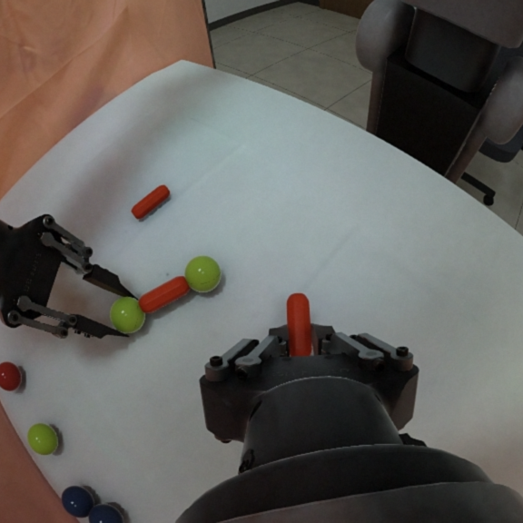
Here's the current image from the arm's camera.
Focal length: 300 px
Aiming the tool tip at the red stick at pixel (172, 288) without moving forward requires 111 mm to the left and 26 mm up.
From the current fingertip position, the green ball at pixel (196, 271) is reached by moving 89 mm to the left, 42 mm up and 28 mm forward.
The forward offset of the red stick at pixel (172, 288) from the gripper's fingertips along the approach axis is 27 mm.
